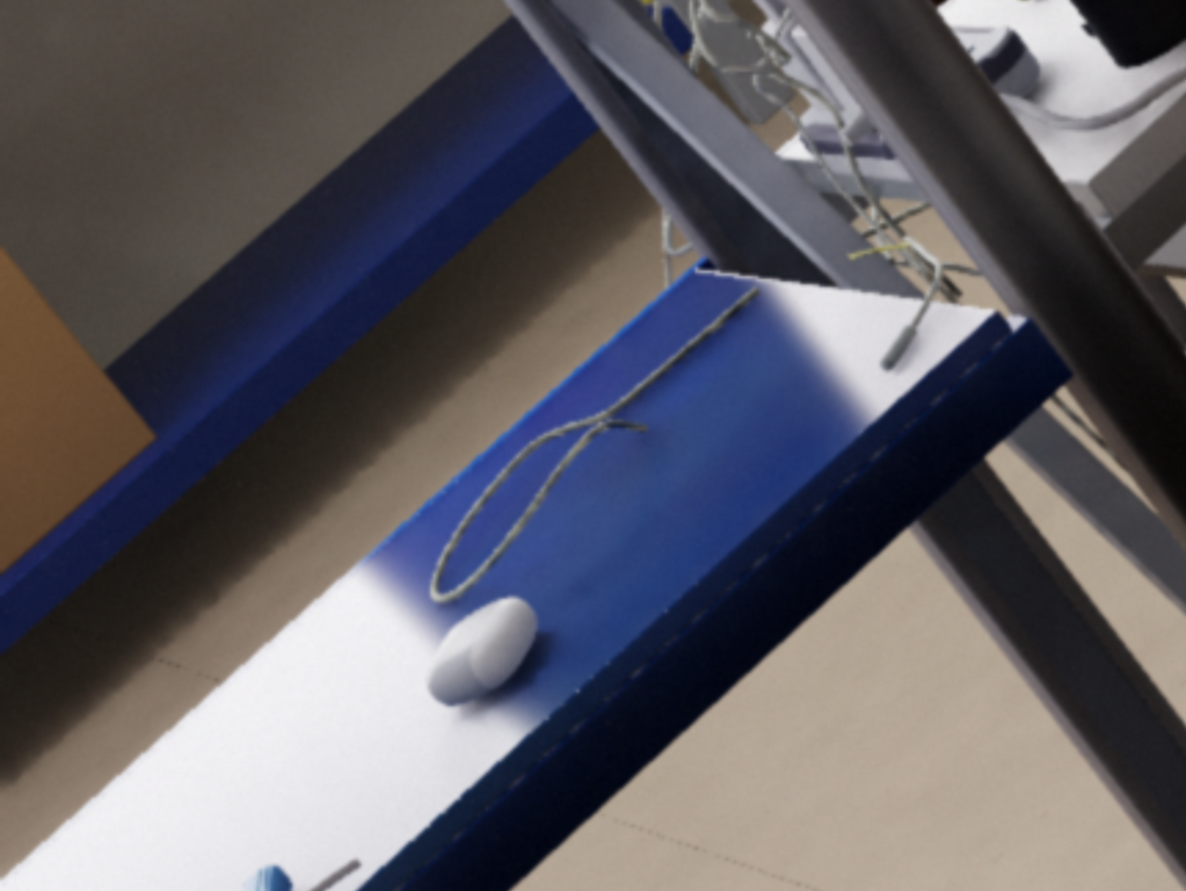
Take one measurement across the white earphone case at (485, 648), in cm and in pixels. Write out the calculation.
Actual span ≈ 6.4 cm
Edge pixels: (435, 699), (529, 605)
Span in the image = √((529 − 435)² + (699 − 605)²) = 133 px
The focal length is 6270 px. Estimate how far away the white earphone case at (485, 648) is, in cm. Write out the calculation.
Depth = focal length × actual span / span in the image = 6270 × 6.4 / 133 = 301.7 cm
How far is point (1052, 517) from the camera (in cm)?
480.5
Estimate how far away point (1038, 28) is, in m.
3.260
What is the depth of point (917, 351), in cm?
301.4
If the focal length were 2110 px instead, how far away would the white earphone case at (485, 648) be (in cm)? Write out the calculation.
Depth = focal length × actual span / span in the image = 2110 × 6.4 / 133 = 101.5 cm
